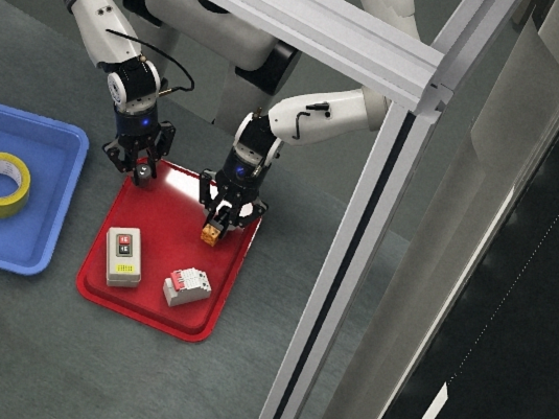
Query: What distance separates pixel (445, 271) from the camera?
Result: around 188cm
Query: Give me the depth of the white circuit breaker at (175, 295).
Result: around 293cm
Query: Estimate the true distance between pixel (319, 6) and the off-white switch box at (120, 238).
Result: around 161cm
